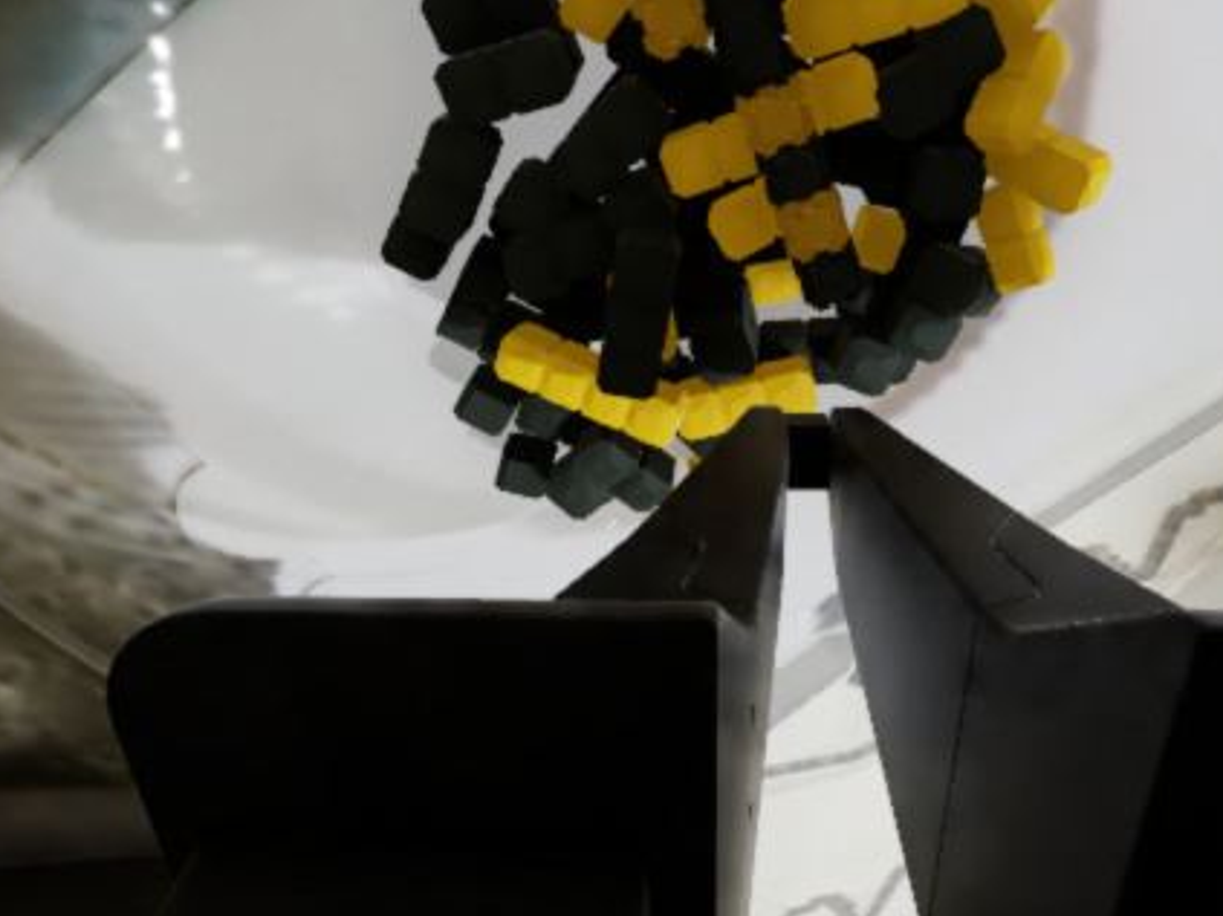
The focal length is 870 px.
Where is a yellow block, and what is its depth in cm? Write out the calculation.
Pixel: (1001, 218)
Opposite edges: (998, 184), (1029, 285)
Size in pixels = √((1029 − 998)² + (285 − 184)²) = 106 px
Real size ≈ 1.4 cm
Depth = focal length × real size ÷ size in pixels = 870 × 1.4 ÷ 106 = 11.5 cm
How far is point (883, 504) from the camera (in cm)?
8.3
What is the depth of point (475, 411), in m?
0.136
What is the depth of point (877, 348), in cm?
12.4
